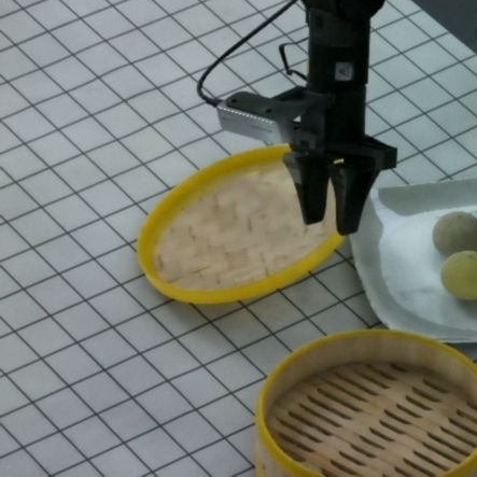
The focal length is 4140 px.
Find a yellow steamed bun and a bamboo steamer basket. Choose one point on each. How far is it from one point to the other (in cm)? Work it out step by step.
Yellow steamed bun: pixel (472, 281), depth ≈ 392.8 cm
Bamboo steamer basket: pixel (446, 366), depth ≈ 382.5 cm
Gap across the image ≈ 7.9 cm
Depth gap = 392.8 - 382.5 = 10.3 cm
Distance = √(gap across the image² + depth gap²) = √(7.9² + 10.3²) = 13.0 cm
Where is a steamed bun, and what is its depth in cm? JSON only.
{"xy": [464, 234], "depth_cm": 397.9}
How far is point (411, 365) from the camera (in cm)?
384.6
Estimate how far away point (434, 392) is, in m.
3.821
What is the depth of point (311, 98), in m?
3.840
